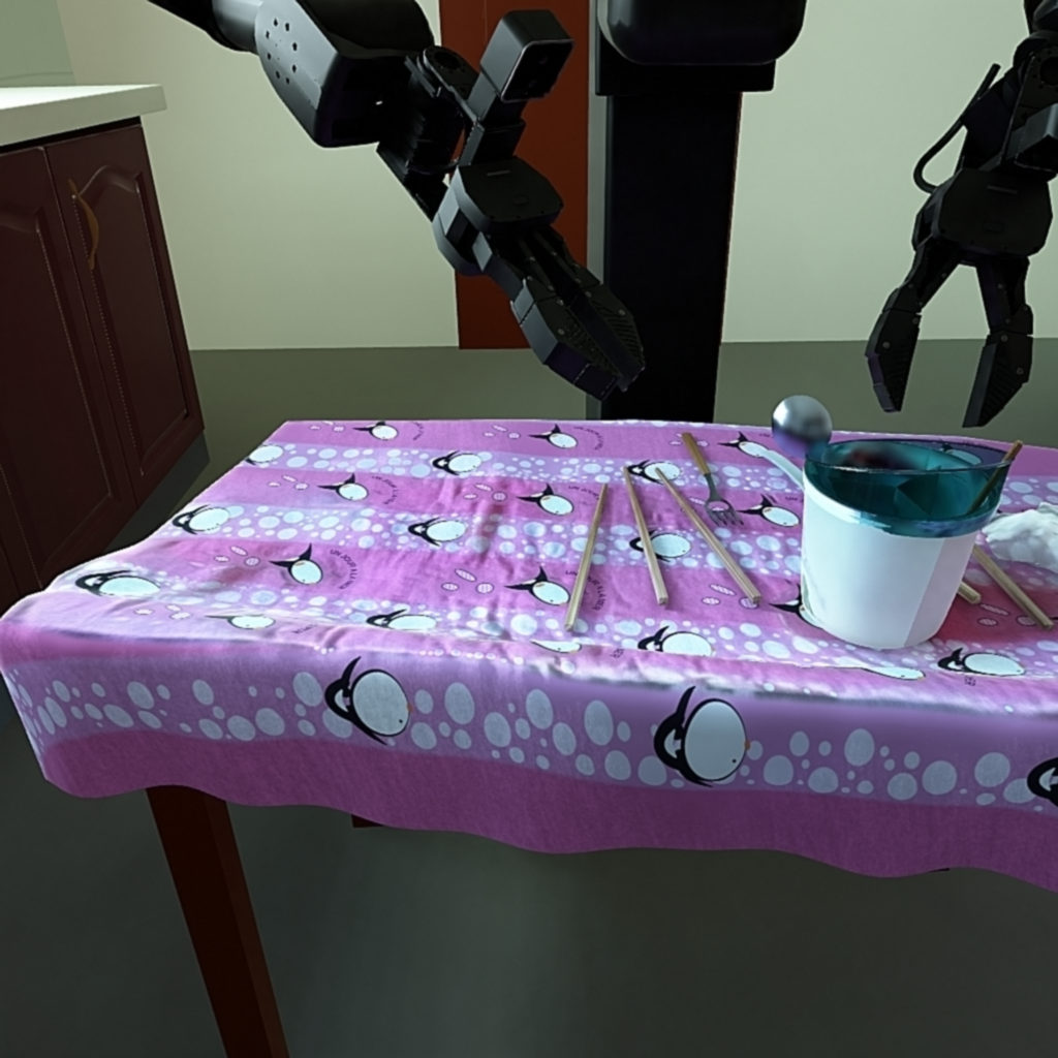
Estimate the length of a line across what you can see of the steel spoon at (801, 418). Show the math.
Real size: about 4.3 cm
Edge pixels: (801, 395), (801, 458)
Apparent size = 458 - 395 = 63 px
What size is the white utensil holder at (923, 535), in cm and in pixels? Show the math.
Real size: about 15.2 cm
Edge pixels: (905, 646), (909, 439)
Apparent size = sqrt((909 - 905)^2 + (646 - 439)^2) = 207 px
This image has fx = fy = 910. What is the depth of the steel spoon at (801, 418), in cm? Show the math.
Distance from the camera = focal length * real size / apparent size = 910 * 4.3 / 63 = 62.1 cm
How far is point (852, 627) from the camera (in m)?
0.621
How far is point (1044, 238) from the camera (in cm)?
66.5
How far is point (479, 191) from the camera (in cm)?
62.8
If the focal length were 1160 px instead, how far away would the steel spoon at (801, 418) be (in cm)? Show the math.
Distance from the camera = focal length * real size / apparent size = 1160 * 4.3 / 63 = 79.2 cm
